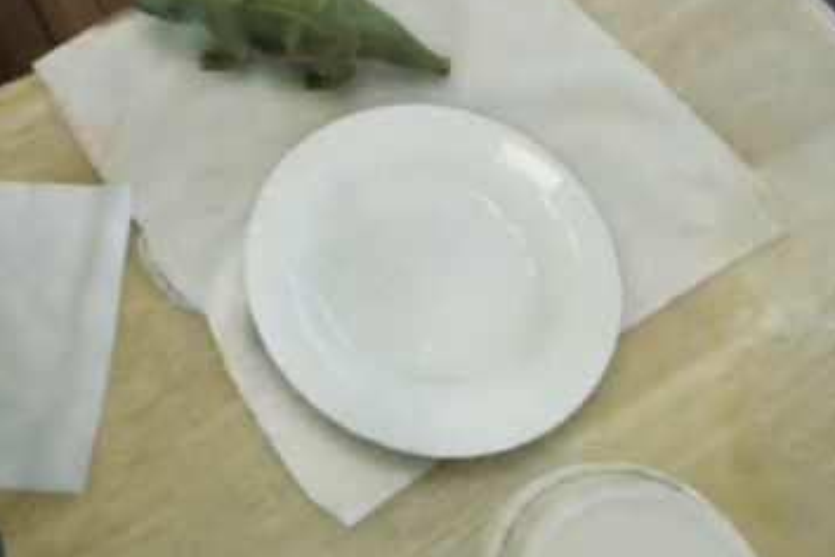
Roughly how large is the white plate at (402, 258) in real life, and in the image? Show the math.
Actual span ≈ 17.1 cm
Opposite edges: (245, 280), (619, 280)
Apparent span = 619 - 245 = 374 px
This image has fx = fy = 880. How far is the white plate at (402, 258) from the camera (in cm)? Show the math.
Depth = focal length · actual span / apparent span = 880 · 17.1 / 374 = 40.2 cm
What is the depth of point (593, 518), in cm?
25.9
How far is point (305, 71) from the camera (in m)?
0.473
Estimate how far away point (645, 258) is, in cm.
43.0
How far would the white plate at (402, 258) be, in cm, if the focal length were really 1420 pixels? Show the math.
Depth = focal length · actual span / apparent span = 1420 · 17.1 / 374 = 64.9 cm
